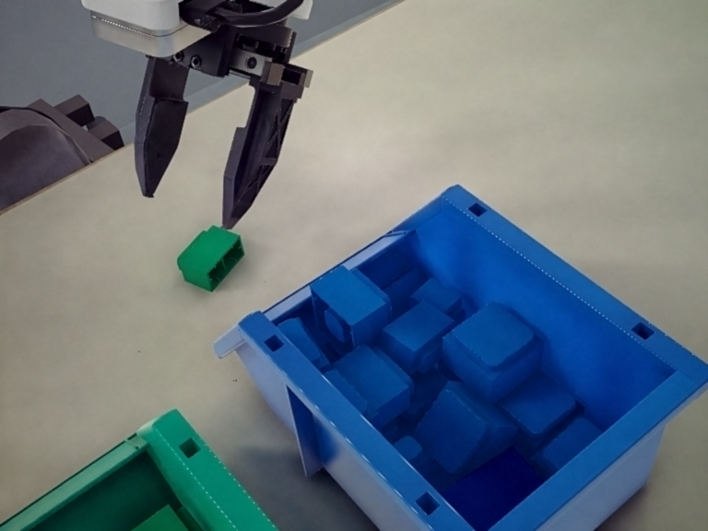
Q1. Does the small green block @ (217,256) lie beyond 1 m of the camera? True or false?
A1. False

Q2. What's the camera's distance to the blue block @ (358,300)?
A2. About 0.392 m

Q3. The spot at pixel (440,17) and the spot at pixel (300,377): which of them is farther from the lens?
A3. The spot at pixel (440,17)

